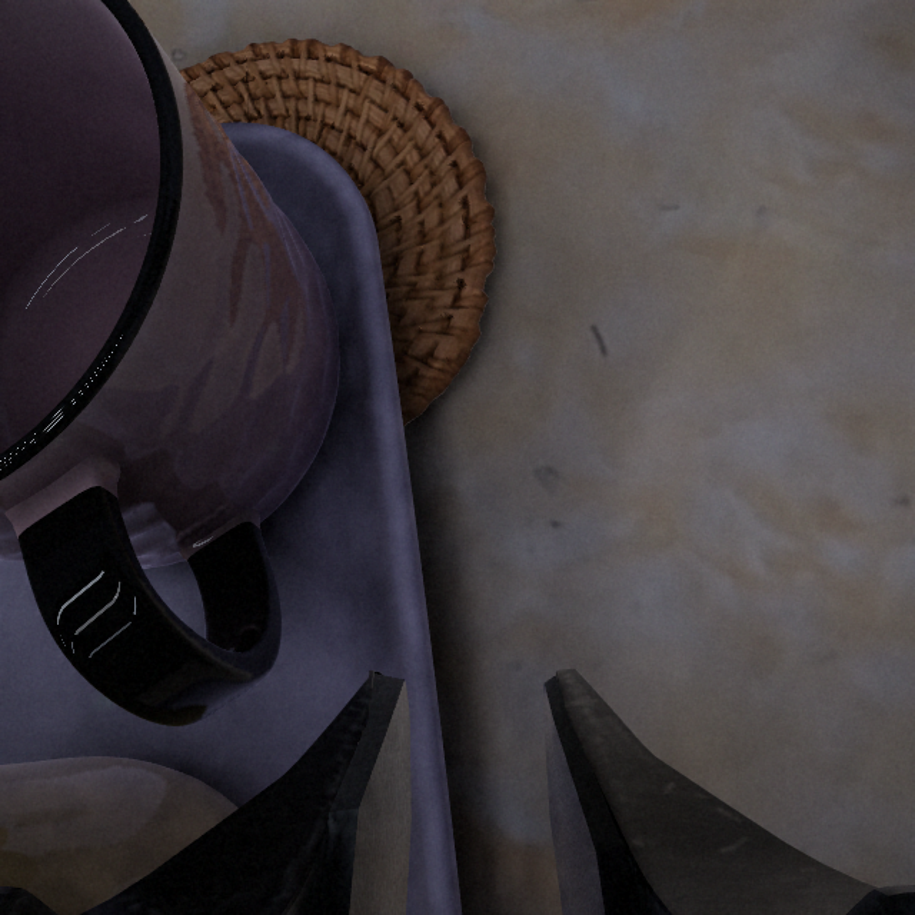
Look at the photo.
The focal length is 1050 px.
Input: Horizontal alignment with the spot at (508, 339) requires moving which way, left or right?
Output: right
Input: Operator question: is the spot at (258, 110) to the gripper's left in this view?
Output: Yep.
Input: How far are you from the spot at (698, 13)? Measure from the fingertips. I need it in cm. Just the number.
Output: 16.5
Input: Find the depth of the spot at (508, 339). I need it in cm. Just the number.
Output: 22.5
Input: how much further does the gripper need to advance to be level with the spot at (258, 110)
I need it in cm. Just the number.
Output: 15.1
